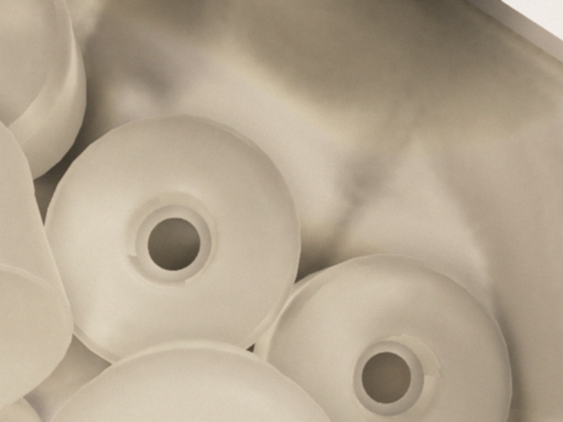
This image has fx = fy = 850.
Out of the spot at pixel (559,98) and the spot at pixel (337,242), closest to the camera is the spot at pixel (559,98).
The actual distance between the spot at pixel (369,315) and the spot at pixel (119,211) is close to six centimetres.
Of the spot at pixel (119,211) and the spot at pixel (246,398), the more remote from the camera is the spot at pixel (119,211).
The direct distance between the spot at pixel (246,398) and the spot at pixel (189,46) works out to nine centimetres.
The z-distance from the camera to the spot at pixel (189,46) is nineteen centimetres.
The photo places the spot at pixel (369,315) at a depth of nineteen centimetres.
